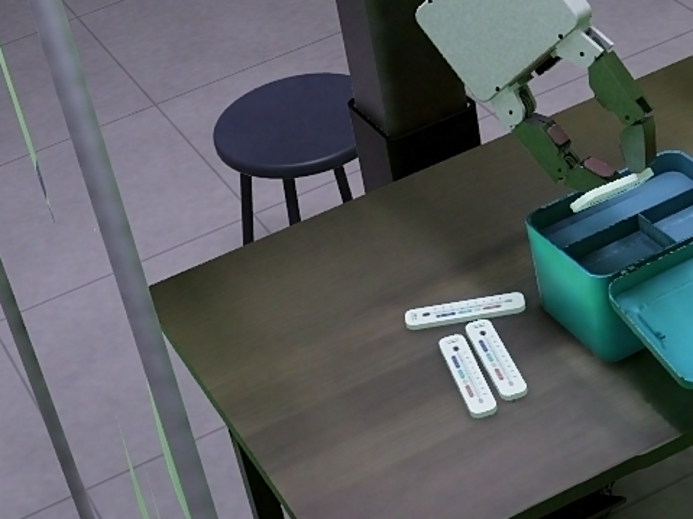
1. Which has the larger depth value, the spot at pixel (525, 323) or the white thermometer at (593, 198)?
the spot at pixel (525, 323)
2. what depth is the spot at pixel (235, 233) at
approximately 3.57 m
3. From where this photo was taken, how far away is the spot at pixel (583, 424)?
approximately 1.82 m
4. Say which is more distant from the camera: the spot at pixel (197, 375) or the spot at pixel (444, 146).
the spot at pixel (444, 146)
5. From the camera, how far is the spot at pixel (576, 112)?
approximately 2.33 m
6. If you stretched a string from the spot at pixel (410, 252) straight to the white thermometer at (593, 198), how long would it be?
approximately 0.49 m
